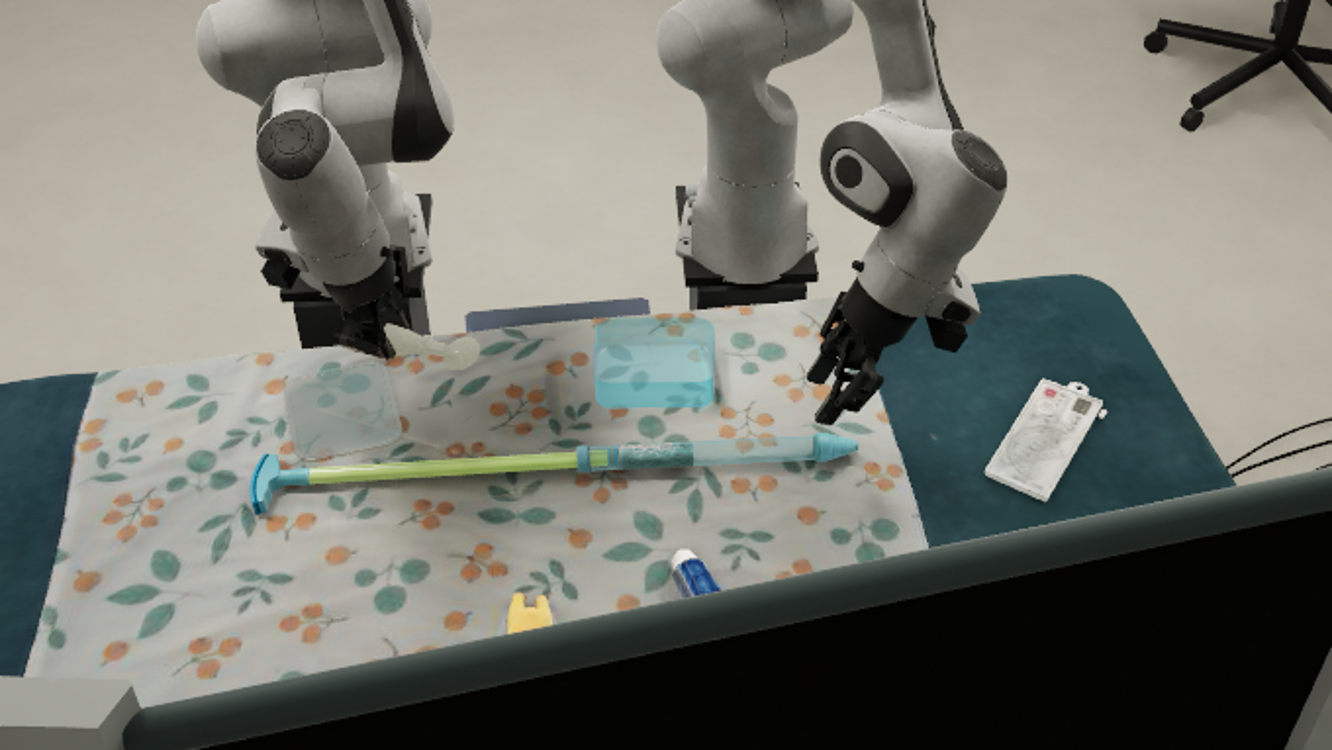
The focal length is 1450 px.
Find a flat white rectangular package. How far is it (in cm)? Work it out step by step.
Location: (1027, 470)
Edges: (1016, 418), (1073, 454)
Span in the image = sqrt((1073 - 1016)^2 + (454 - 418)^2) = 67 px
Physical span: about 7.7 cm
Depth = focal length * physical span / span in the image = 1450 * 7.7 / 67 = 166.6 cm
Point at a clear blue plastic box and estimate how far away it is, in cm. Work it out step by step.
Location: (655, 369)
Edges: (594, 363), (714, 363)
Span in the image = 714 - 594 = 120 px
Physical span: about 14.4 cm
Depth = focal length * physical span / span in the image = 1450 * 14.4 / 120 = 174.0 cm
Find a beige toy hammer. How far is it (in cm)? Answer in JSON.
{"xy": [469, 355], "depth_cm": 159.0}
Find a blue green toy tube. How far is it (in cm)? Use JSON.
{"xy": [794, 447], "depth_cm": 159.5}
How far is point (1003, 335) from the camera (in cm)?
179.6
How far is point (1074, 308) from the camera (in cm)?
184.2
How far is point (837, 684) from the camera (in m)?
0.56
